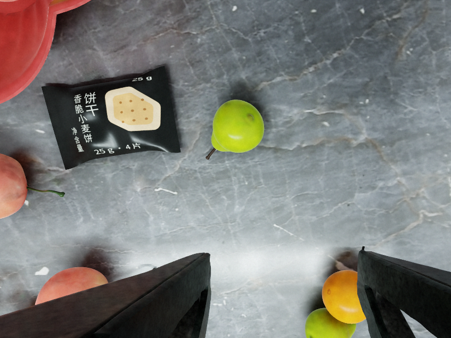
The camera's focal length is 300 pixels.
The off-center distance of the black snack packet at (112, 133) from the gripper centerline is 3.9 inches left.
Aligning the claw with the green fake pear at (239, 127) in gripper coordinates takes 0.8 inches left and 1.7 inches up.
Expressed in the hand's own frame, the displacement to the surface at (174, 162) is 2.6 inches left, 0.7 inches up and 4.0 inches forward.
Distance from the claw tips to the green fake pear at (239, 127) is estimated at 3.3 inches.
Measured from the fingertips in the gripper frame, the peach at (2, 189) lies 6.4 inches left, 0.2 inches up and 3.0 inches forward.
